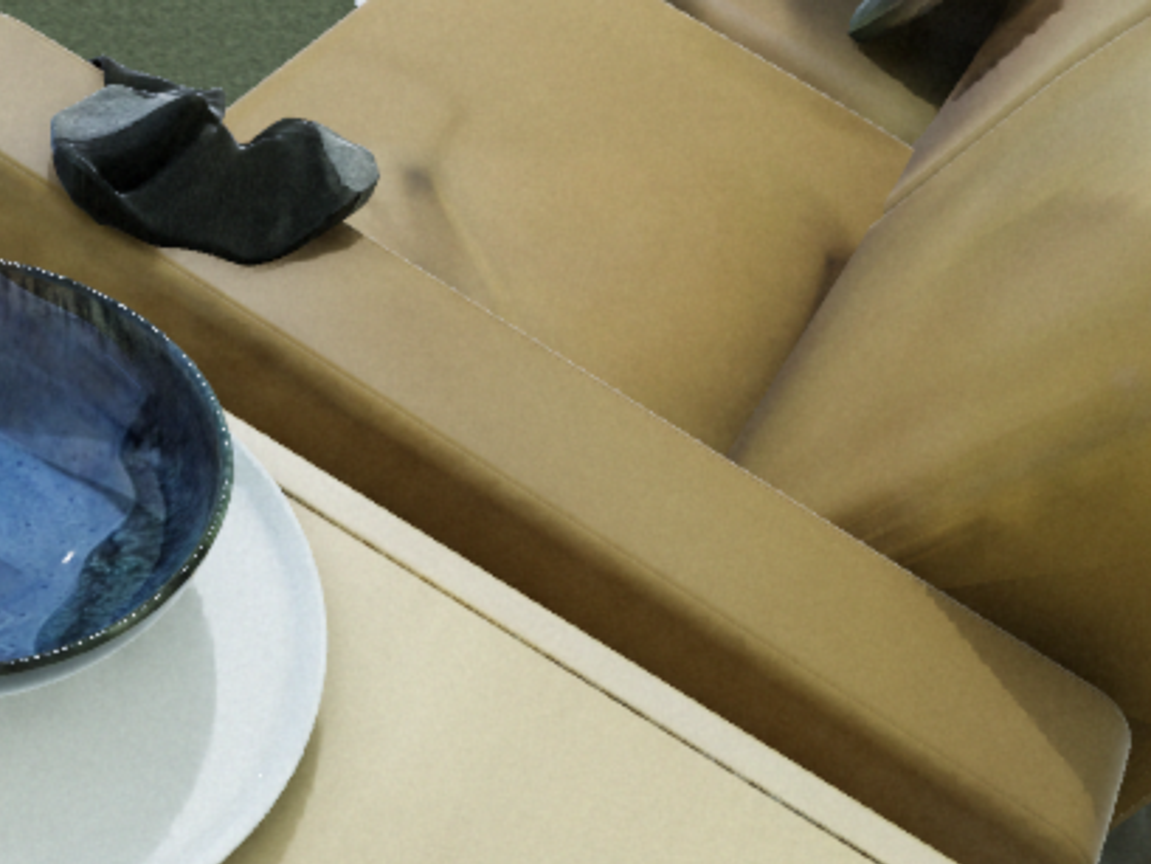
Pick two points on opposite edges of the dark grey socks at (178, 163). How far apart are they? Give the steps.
Physical size ≈ 14.9 cm
Endpoints: (50, 120), (343, 220)
Size in the image = √((343 − 50)² + (220 − 120)²) = 310 px
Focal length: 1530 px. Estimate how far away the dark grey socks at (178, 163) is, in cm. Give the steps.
Distance = focal length × physical size ÷ size in the image = 1530 × 14.9 ÷ 310 = 73.5 cm
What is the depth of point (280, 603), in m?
0.583
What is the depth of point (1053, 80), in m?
1.170
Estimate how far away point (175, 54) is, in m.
1.946
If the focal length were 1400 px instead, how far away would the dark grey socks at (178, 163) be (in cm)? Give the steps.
Distance = focal length × physical size ÷ size in the image = 1400 × 14.9 ÷ 310 = 67.3 cm
